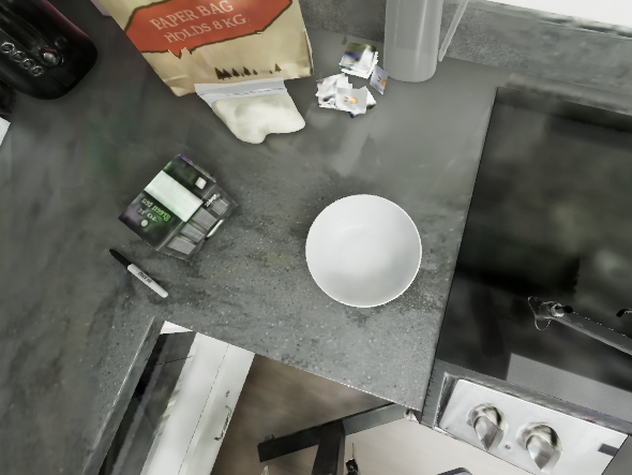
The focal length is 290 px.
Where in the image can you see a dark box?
(167, 226)

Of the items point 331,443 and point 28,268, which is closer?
point 28,268

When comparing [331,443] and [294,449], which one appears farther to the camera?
[294,449]

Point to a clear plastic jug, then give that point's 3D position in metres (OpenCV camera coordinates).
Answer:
(403, 56), at (0.156, -0.313, 0.508)

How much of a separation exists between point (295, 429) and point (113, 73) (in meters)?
1.30

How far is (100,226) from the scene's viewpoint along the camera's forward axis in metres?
0.58

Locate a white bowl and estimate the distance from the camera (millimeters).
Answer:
(357, 252), 492 millimeters

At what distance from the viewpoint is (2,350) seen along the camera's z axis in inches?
21.20

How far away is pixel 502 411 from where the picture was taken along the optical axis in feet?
1.32

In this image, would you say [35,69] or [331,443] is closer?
[35,69]

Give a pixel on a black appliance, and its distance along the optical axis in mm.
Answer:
(19, 35), 573 mm

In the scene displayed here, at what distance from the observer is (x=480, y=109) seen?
20.96 inches

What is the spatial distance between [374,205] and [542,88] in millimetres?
412

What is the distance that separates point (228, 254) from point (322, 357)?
0.23 meters

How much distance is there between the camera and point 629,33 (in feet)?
1.39

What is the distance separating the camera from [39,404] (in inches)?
19.88

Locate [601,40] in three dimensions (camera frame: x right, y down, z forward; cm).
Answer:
(46.4, -31.8, 44.0)

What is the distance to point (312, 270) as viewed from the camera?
0.44m

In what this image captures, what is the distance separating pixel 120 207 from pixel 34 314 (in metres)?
0.22

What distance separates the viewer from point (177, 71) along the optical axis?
20.39 inches

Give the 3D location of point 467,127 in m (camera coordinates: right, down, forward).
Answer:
(0.286, -0.204, 0.527)
